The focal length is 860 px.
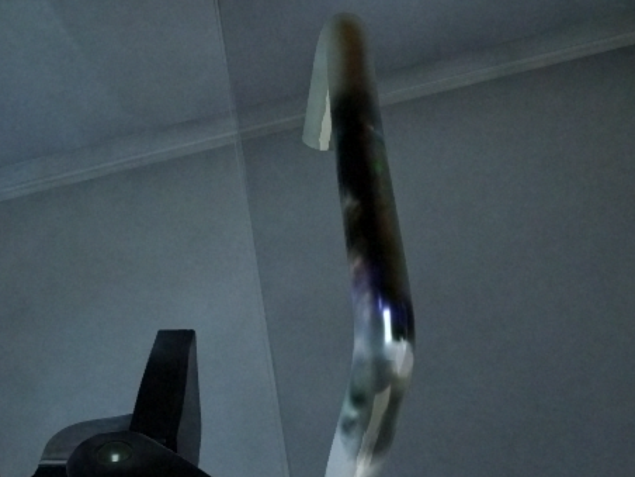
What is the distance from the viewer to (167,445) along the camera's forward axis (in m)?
0.117

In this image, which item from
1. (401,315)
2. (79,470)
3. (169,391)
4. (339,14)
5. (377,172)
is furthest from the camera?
(339,14)

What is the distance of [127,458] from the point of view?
0.352 ft

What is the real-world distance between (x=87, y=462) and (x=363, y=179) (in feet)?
0.747

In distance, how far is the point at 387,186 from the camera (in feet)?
1.067

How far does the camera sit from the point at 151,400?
12.6cm

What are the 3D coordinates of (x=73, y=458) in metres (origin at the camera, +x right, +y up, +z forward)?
(-0.030, -0.027, 0.107)

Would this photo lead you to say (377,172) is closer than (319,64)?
Yes

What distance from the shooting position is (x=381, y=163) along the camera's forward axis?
0.332 metres

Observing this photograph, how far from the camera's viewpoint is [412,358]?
289 millimetres

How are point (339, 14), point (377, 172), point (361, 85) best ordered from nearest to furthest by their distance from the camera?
point (377, 172) → point (361, 85) → point (339, 14)

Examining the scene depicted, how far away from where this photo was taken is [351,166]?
330 mm

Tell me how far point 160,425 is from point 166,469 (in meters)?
0.015

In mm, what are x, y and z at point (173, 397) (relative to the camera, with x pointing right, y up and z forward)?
(-21, -23, 127)

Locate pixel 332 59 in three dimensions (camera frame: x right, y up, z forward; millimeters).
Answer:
(6, 78, 374)

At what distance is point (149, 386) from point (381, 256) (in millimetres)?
179

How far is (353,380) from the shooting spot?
0.292 m

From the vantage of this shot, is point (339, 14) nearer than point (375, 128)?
No

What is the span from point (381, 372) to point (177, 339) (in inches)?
5.82

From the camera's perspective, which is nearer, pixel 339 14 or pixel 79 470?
pixel 79 470

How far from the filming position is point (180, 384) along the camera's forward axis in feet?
0.426

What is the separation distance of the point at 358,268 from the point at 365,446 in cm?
6.1

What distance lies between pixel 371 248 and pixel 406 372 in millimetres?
45
